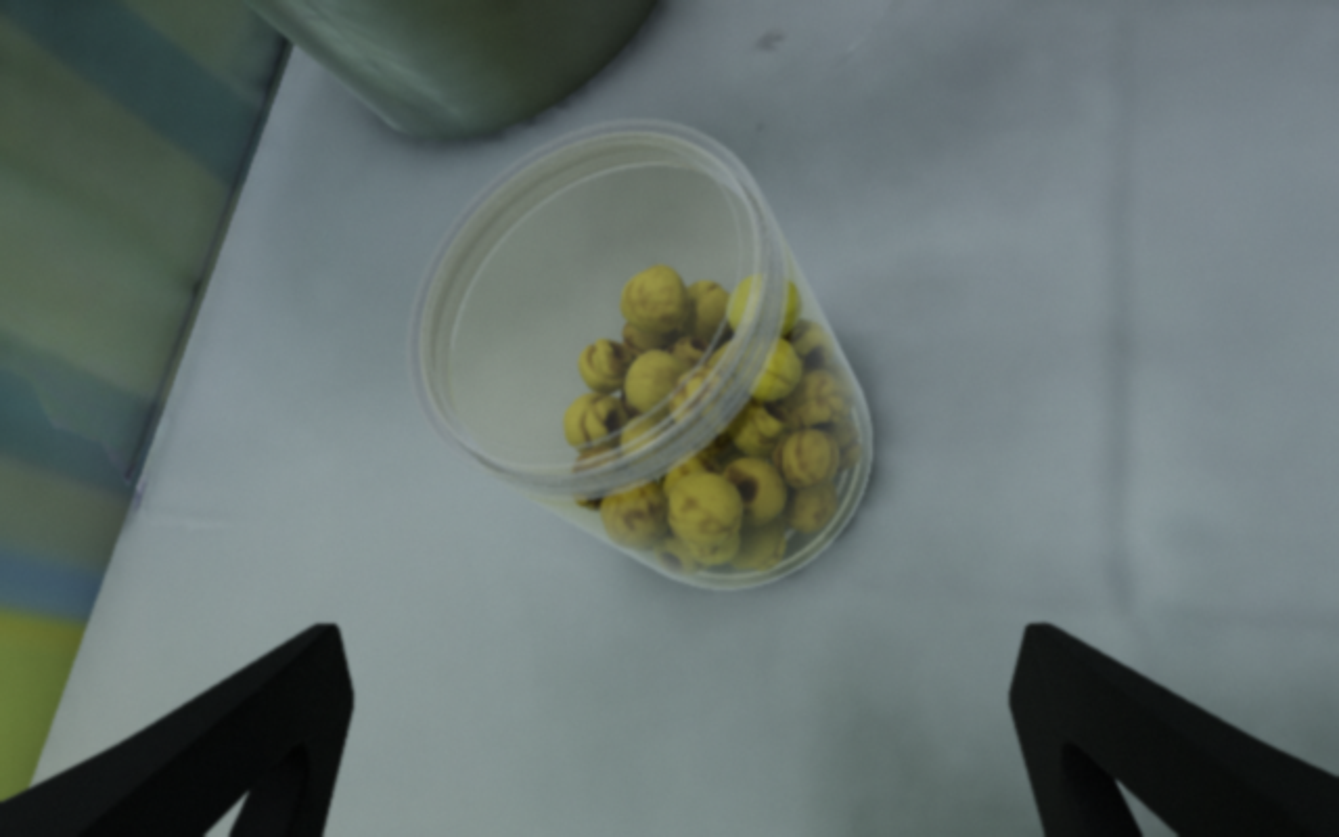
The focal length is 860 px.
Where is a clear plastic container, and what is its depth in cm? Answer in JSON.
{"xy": [618, 279], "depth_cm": 20.3}
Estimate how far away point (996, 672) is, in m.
0.250
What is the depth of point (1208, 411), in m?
0.254
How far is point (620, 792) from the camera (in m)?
0.280
